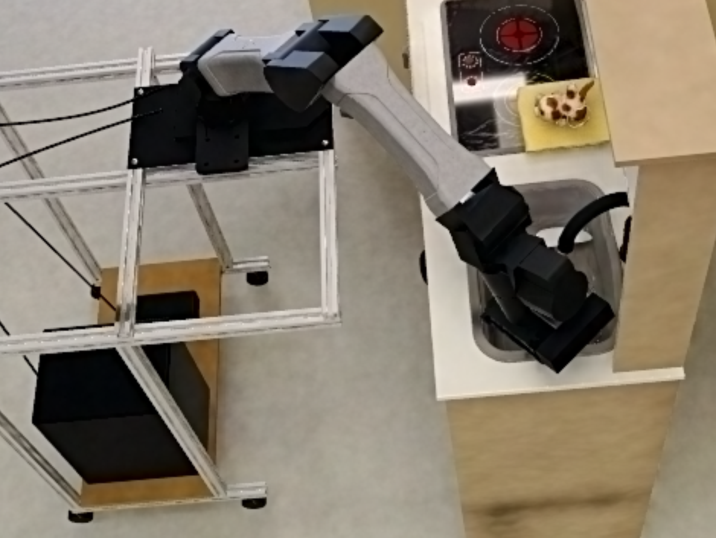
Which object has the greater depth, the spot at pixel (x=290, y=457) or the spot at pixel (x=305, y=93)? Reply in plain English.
The spot at pixel (x=290, y=457) sits farther back.
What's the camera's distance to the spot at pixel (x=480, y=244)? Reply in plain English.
Looks like 1.19 meters.
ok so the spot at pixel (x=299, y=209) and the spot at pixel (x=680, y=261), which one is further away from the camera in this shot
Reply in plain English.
The more distant is the spot at pixel (x=299, y=209).
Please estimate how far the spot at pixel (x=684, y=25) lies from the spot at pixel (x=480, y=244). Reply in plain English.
I'd say 0.30 meters.
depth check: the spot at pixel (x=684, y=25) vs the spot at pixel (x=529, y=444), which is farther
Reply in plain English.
That's the spot at pixel (x=529, y=444).
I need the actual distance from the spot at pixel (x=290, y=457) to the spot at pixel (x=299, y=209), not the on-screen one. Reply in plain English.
The distance is about 0.52 meters.
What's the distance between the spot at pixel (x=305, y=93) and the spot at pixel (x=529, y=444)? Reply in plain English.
Looks like 0.57 meters.
